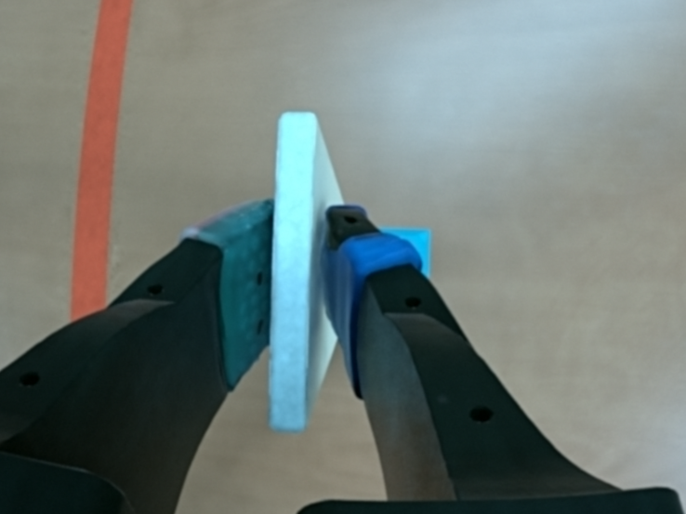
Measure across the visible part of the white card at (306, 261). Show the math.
Real size ≈ 4.9 cm
Opposite edges: (299, 432), (313, 113)
Size in the image = √((313 − 299)² + (432 − 113)²) = 319 px
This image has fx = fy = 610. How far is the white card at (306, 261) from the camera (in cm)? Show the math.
Depth = focal length × real size / size in the image = 610 × 4.9 / 319 = 9.4 cm
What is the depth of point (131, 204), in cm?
29.2
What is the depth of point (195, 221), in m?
0.29
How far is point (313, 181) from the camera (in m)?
0.09
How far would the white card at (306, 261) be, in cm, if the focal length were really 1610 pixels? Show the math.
Depth = focal length × real size / size in the image = 1610 × 4.9 / 319 = 24.7 cm
